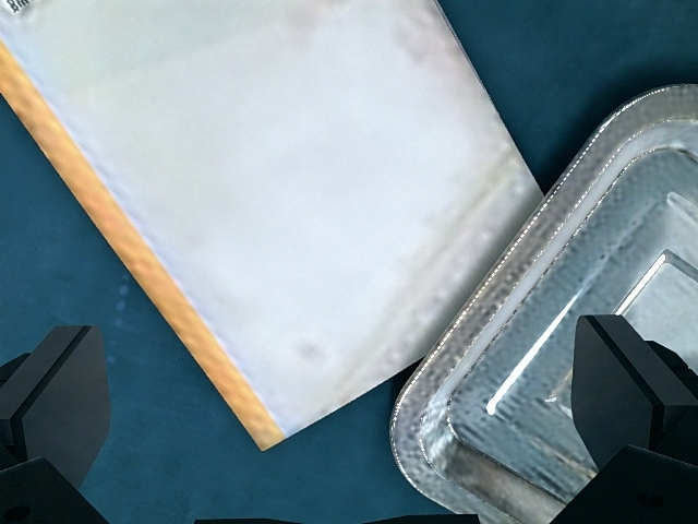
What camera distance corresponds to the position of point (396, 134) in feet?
0.963

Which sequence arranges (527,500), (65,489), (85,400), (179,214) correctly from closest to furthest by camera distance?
(65,489) → (85,400) → (179,214) → (527,500)

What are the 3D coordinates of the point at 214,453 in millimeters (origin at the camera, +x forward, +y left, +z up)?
(337, 56, -79)

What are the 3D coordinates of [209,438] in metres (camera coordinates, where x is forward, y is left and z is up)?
(0.335, 0.057, -0.072)

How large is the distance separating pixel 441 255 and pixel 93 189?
0.430ft

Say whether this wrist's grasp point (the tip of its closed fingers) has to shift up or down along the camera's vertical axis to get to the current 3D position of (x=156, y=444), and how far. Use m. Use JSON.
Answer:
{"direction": "down", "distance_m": 0.057}

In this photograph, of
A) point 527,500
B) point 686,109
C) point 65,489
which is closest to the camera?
point 65,489

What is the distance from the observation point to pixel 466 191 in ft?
0.986

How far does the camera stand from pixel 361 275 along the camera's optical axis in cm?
31.0

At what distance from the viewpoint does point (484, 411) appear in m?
0.328

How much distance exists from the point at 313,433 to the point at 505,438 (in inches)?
3.09

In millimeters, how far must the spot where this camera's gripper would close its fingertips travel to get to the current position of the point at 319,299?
159

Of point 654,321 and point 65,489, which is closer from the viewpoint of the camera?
point 65,489

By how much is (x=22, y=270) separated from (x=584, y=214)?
0.697 ft

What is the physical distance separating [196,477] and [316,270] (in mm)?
105

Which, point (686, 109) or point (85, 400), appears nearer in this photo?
point (85, 400)

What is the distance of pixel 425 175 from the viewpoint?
0.979 feet

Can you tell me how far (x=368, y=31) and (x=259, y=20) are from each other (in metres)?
0.038

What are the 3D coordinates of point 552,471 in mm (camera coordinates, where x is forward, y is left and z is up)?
(338, -84, -86)

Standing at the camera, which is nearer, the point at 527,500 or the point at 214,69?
the point at 214,69

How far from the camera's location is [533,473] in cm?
33.8

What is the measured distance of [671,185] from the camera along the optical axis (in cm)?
30.2

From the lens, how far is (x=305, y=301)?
313mm

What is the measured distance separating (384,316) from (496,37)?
111 millimetres

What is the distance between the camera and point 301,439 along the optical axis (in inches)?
13.21

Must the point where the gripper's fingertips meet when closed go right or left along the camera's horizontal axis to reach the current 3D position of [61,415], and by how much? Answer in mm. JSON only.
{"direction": "left", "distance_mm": 42}

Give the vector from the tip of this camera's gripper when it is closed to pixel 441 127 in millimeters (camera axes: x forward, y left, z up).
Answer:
(138, -35, 66)
